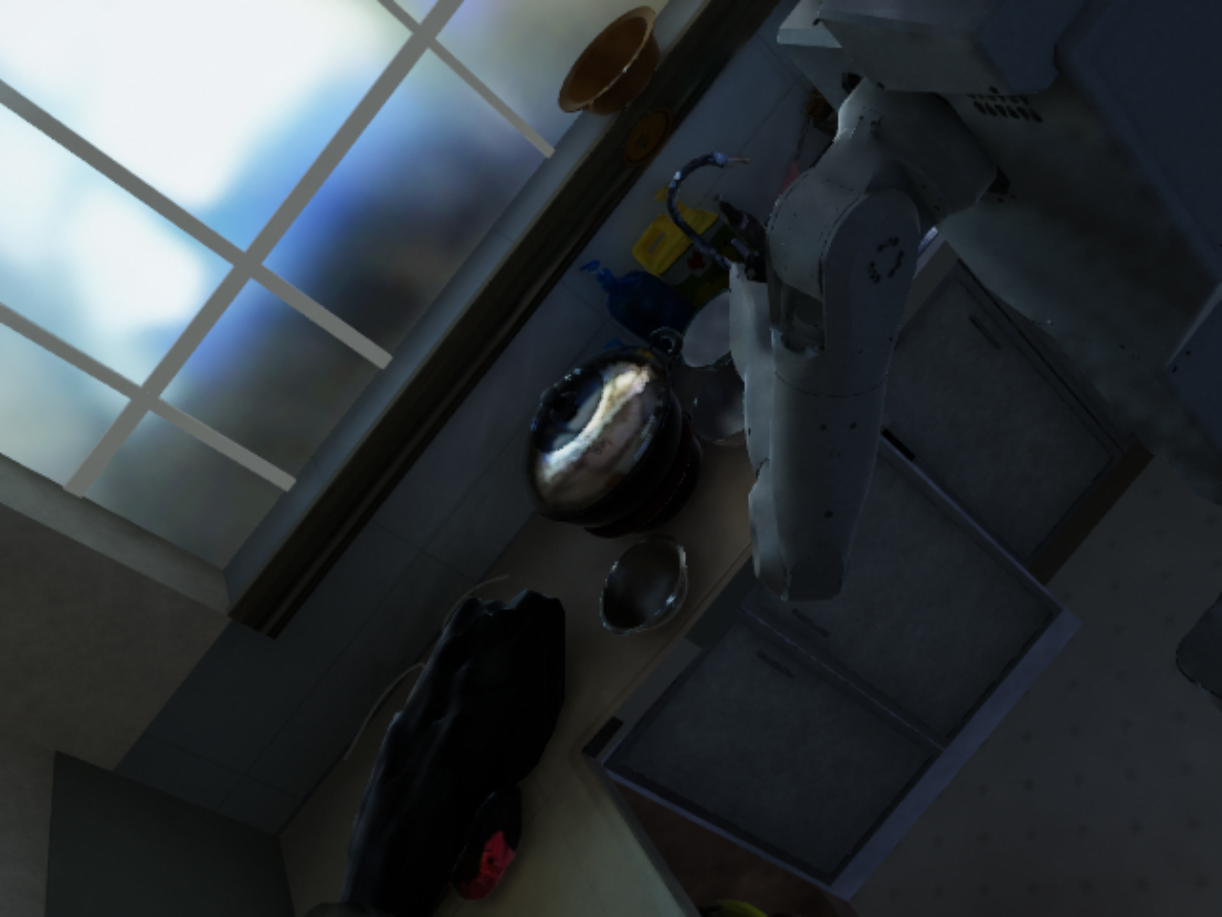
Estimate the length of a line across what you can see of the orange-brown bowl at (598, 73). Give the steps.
Actual span: about 20.4 cm
Opposite edges: (571, 112), (652, 30)
Span in the image = sqrt((652 - 571)^2 + (112 - 30)^2) = 115 px
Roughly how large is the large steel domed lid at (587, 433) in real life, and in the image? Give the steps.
Actual span: about 33.7 cm
Opposite edges: (525, 496), (662, 359)
Span in the image = sqrt((662 - 525)^2 + (496 - 359)^2) = 194 px
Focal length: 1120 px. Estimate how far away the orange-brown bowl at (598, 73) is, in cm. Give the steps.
Distance from the camera = focal length * actual span / span in the image = 1120 * 20.4 / 115 = 198.7 cm
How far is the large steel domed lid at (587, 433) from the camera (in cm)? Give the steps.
Distance from the camera = focal length * actual span / span in the image = 1120 * 33.7 / 194 = 194.6 cm
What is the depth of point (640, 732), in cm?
186.1
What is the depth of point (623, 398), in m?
1.85
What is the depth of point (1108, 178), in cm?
87.8
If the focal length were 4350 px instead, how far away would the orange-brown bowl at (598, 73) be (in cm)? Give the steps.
Distance from the camera = focal length * actual span / span in the image = 4350 * 20.4 / 115 = 771.7 cm
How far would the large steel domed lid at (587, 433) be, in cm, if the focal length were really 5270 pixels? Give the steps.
Distance from the camera = focal length * actual span / span in the image = 5270 * 33.7 / 194 = 915.5 cm
